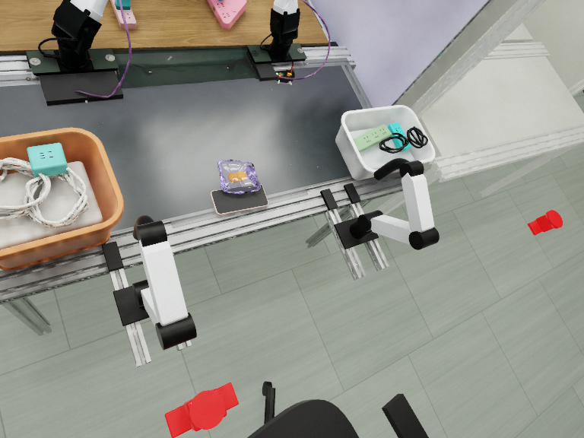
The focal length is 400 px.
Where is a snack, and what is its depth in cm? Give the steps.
Position in the image: (236, 179)
Edges: (220, 176), (256, 176)
Apparent size = 256 − 220 = 36 px
Actual size ≈ 10.0 cm
Distance = focal length × actual size ÷ apparent size = 400 × 10.0 ÷ 36 = 111.1 cm
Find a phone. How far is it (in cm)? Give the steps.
Position in the image: (220, 203)
Edges: (213, 203), (265, 193)
Apparent size = √((265 − 213)² + (203 − 193)²) = 53 px
Actual size ≈ 15.1 cm
Distance = focal length × actual size ÷ apparent size = 400 × 15.1 ÷ 53 = 114.0 cm
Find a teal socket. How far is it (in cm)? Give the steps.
Position in the image: (44, 159)
Edges: (45, 144), (49, 175)
Apparent size = √((49 − 45)² + (175 − 144)²) = 31 px
Actual size ≈ 6.4 cm
Distance = focal length × actual size ÷ apparent size = 400 × 6.4 ÷ 31 = 82.6 cm
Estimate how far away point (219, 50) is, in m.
1.268
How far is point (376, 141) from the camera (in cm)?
126.4
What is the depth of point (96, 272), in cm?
87.9
